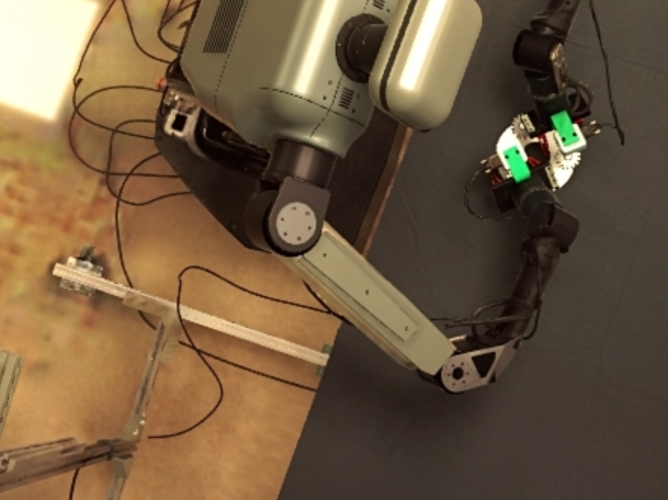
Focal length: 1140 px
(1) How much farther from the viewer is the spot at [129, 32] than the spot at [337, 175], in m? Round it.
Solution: ~0.4 metres
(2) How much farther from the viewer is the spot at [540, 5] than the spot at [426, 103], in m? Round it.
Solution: ~0.6 metres
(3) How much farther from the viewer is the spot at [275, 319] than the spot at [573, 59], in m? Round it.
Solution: ~0.9 metres
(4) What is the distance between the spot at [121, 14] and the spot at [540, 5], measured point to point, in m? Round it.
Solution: ~1.4 metres
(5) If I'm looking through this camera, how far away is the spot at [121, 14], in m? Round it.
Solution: ~3.1 metres
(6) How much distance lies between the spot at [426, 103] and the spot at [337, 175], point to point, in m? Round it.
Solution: ~1.2 metres
